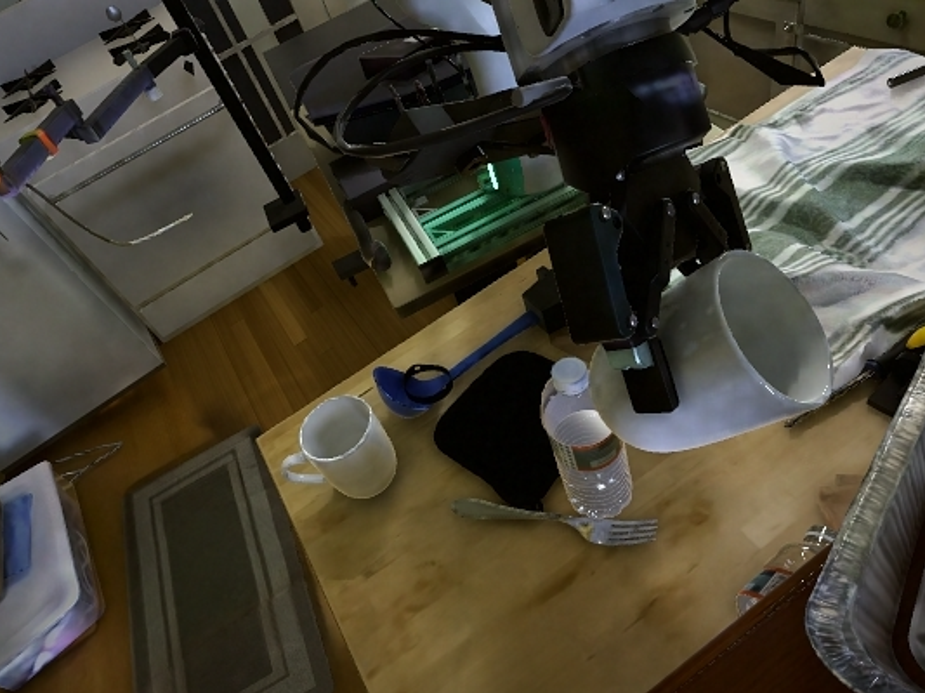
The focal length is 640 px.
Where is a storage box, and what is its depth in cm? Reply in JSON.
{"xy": [37, 619], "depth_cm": 173.5}
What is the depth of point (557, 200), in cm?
102.0
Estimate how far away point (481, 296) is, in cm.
87.4
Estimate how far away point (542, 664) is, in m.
0.557
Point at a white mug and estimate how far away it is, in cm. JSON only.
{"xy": [721, 315], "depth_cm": 28.0}
